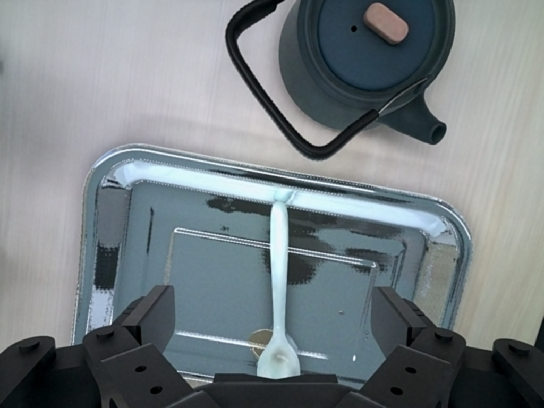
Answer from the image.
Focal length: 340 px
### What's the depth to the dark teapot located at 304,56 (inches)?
Estimated at 6.7 inches.

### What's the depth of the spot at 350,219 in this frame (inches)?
9.2 inches from the camera.

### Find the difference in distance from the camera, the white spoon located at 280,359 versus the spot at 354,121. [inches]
3.5 inches farther.

